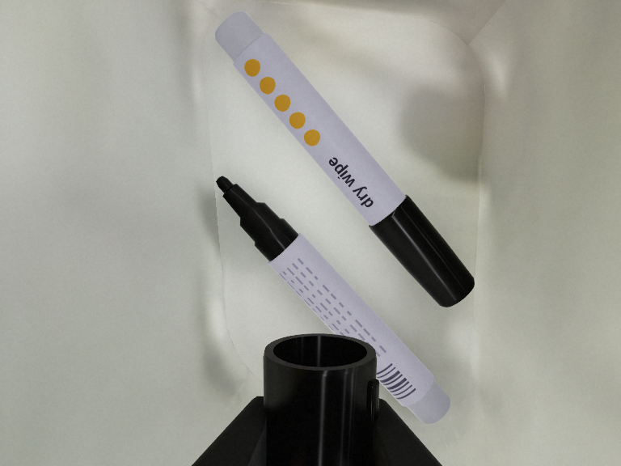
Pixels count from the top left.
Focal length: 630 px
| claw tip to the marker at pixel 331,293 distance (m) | 0.114 |
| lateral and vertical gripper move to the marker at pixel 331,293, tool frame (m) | 0.004 to the right; 0.033 down |
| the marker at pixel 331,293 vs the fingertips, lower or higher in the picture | higher |
